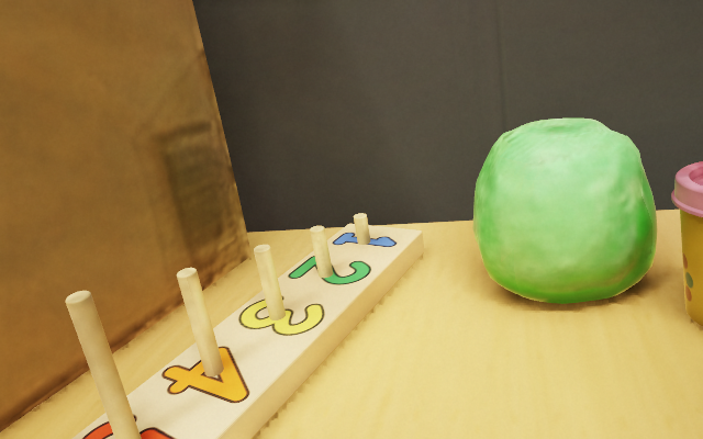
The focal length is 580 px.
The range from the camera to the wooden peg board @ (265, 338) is 0.237 m.
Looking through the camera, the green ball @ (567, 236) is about 0.229 m away.
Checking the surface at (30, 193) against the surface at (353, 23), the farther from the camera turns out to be the surface at (353, 23).
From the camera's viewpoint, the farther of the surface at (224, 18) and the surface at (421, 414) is the surface at (224, 18).
